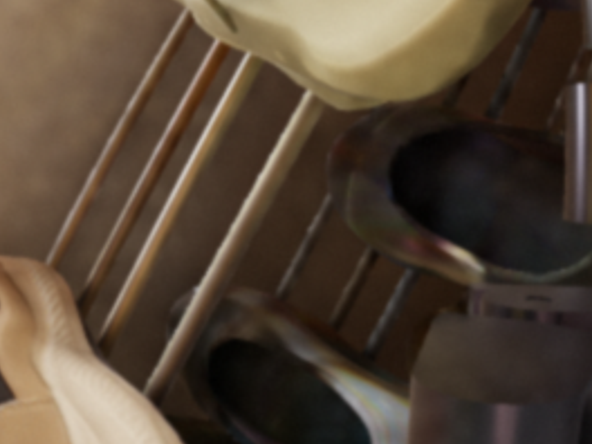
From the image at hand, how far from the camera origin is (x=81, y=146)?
0.421 metres

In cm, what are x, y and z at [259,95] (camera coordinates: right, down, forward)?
(-2.5, -8.6, 47.3)

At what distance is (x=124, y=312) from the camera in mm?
301

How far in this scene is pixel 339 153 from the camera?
1.351 ft

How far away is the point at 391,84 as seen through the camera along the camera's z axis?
0.489 ft

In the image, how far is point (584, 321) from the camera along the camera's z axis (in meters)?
0.066

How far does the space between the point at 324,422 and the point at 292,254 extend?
18.1 centimetres

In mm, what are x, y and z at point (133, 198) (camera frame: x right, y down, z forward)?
(-77, -11, 330)

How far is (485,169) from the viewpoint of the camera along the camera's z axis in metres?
0.360

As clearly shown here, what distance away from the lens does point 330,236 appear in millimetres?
535

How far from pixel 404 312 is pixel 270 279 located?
0.142 meters

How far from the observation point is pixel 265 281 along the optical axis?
20.30 inches

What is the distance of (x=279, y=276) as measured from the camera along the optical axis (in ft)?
1.708

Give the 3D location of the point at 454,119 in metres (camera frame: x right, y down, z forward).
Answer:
(0.075, -0.049, 0.328)
